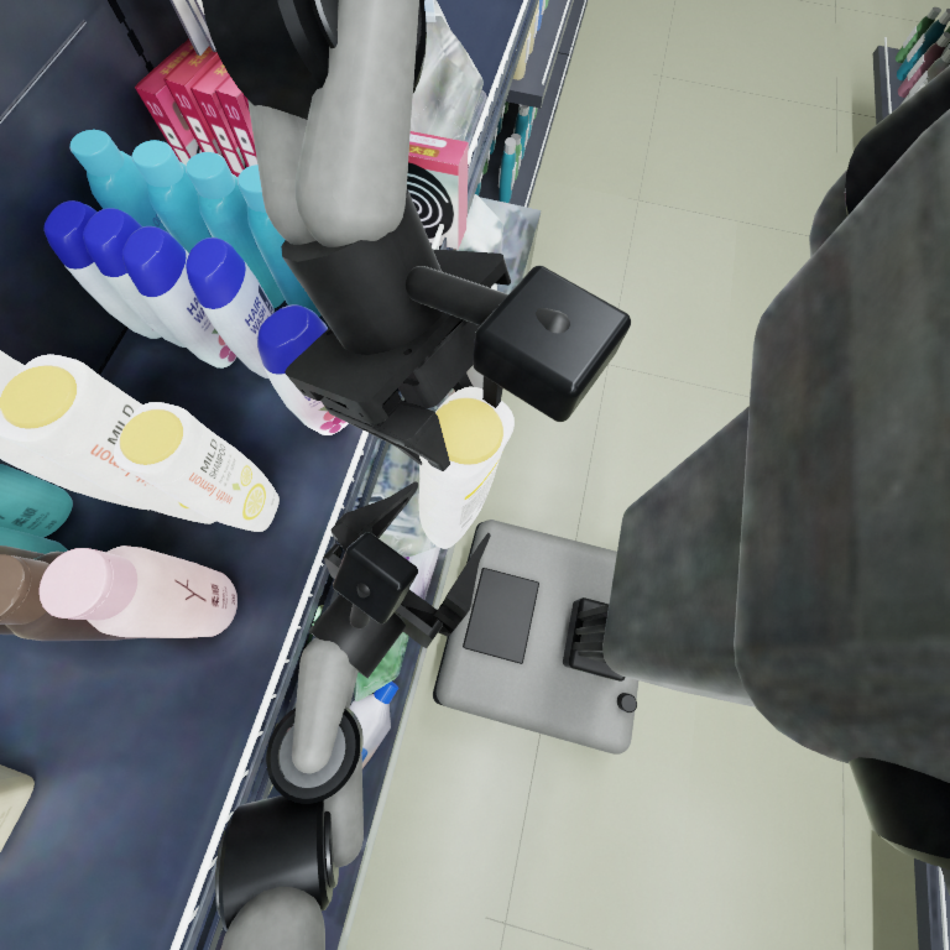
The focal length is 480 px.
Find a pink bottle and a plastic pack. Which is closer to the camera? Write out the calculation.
Pink bottle: at (171, 588), depth ≈ 34.4 cm
Plastic pack: at (469, 73), depth ≈ 55.5 cm
Depths: 34.4 < 55.5
Closer to the camera: pink bottle
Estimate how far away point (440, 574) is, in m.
1.17
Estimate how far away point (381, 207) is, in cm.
16.6
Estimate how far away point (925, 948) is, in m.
0.99
